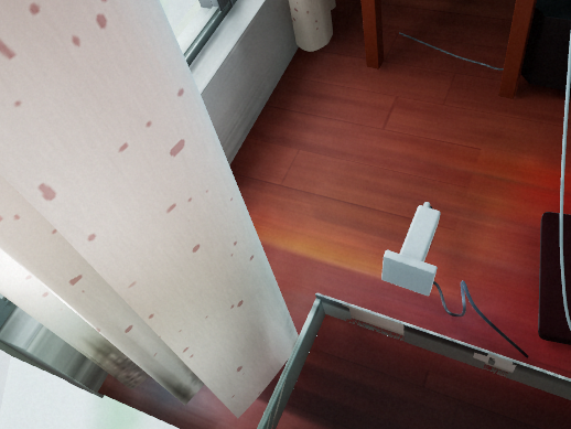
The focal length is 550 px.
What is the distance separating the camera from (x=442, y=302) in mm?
1148

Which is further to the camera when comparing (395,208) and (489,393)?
(395,208)

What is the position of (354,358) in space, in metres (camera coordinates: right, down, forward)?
(0.145, 0.303, 1.151)

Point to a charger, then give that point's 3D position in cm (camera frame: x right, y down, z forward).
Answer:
[423, 231], at (23.1, 2.7, 91.0)

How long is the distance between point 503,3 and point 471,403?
1208mm

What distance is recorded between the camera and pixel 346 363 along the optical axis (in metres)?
1.149

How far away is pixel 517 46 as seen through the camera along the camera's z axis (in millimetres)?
1310

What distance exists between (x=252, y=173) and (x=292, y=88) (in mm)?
317

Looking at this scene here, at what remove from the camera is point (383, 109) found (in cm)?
151.3

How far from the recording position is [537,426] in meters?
1.013

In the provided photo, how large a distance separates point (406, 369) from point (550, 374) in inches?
10.81

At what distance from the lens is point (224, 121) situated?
142.4cm

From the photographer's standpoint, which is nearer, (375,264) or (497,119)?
(375,264)

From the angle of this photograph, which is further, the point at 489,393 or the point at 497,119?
the point at 497,119

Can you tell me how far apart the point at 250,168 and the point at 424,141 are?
465mm

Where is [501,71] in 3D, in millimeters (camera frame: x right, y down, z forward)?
(598, -398, 1509)

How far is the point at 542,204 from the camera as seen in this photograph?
1.262 meters

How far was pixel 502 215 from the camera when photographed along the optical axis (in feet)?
4.155
